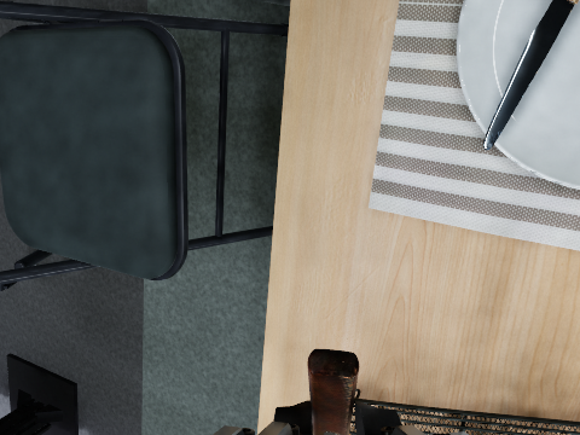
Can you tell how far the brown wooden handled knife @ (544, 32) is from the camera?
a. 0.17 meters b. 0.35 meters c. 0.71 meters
b.

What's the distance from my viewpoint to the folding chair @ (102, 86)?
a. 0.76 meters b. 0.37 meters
a.

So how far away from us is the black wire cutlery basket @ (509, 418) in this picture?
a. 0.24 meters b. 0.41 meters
b.

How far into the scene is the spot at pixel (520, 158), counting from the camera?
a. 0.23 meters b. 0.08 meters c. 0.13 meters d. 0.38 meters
d.

